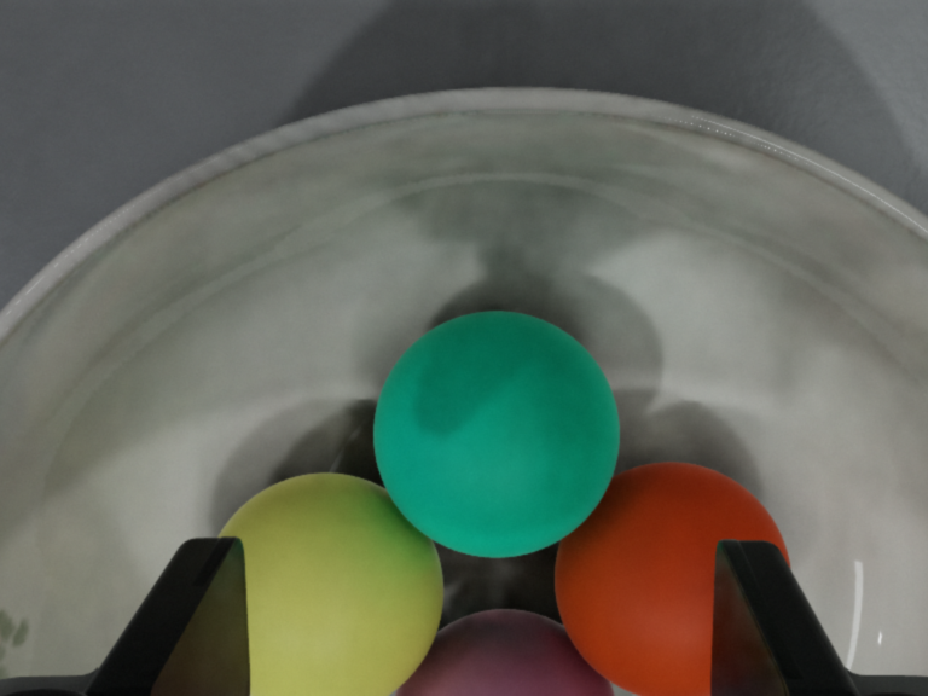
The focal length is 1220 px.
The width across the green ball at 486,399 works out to 3.8 centimetres.
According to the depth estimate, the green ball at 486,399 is 18.1 centimetres from the camera.
